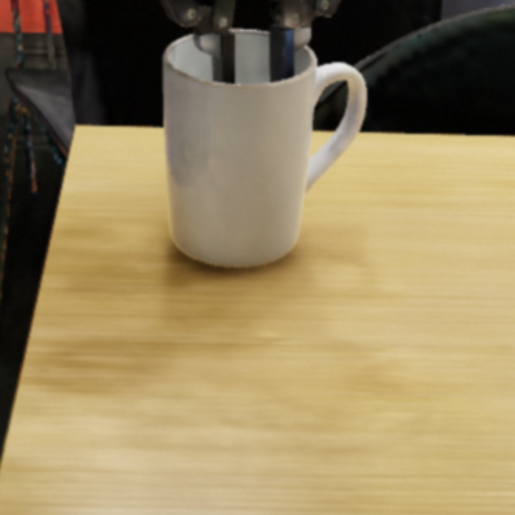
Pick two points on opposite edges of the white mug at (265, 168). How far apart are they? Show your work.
Real span ~ 14.2 cm
Endpoints: (265, 31), (265, 264)
Span in pixels = 264 - 31 = 233 px
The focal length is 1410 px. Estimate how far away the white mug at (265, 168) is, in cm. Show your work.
Depth = focal length * real span / span in pixels = 1410 * 14.2 / 233 = 85.9 cm
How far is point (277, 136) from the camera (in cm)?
80.6
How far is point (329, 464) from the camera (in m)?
0.68
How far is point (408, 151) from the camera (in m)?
1.00
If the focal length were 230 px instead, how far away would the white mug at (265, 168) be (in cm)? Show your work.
Depth = focal length * real span / span in pixels = 230 * 14.2 / 233 = 14.0 cm
